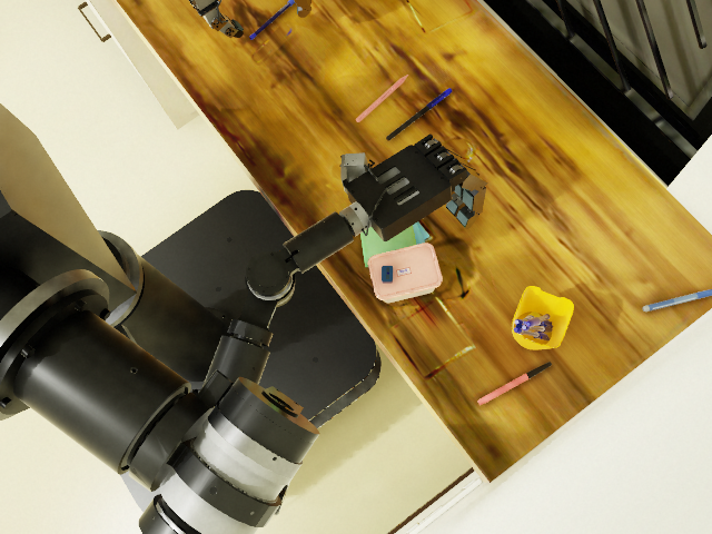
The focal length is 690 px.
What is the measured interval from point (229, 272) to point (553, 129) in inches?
31.90

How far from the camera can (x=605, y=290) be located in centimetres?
114.5

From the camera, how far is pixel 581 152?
1.22 meters

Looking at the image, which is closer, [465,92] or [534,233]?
[534,233]

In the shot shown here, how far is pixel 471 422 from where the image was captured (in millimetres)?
1103

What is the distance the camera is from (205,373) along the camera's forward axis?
150.1 cm

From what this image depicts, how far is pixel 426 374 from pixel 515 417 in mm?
155

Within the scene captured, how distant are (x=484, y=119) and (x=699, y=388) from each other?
949 millimetres

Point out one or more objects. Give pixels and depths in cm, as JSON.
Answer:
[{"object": "black pen", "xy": [413, 119], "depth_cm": 126.1}]

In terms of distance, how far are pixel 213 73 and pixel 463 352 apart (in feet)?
2.34

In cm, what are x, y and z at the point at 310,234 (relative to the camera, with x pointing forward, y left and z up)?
(96.7, 6.3, 4.6)

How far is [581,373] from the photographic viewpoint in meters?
1.11

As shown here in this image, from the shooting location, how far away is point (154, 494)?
59.38 inches

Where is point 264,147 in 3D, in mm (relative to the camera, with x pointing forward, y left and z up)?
(1282, 170, 221)

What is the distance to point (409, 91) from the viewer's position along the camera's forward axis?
128.9 cm

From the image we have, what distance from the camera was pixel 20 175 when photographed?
72.1cm

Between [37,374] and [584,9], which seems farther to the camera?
[584,9]

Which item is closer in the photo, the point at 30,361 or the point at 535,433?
the point at 30,361
